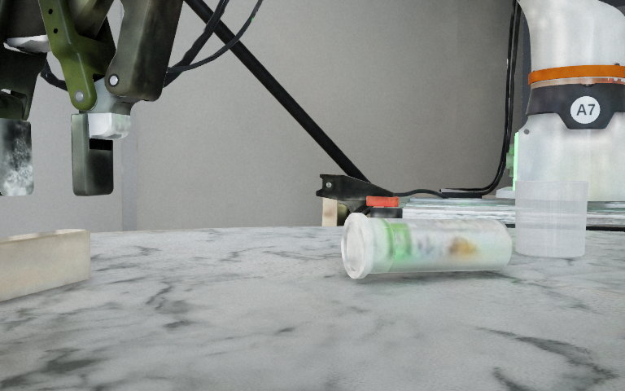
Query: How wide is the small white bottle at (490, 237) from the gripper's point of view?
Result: Looks like 28 millimeters.
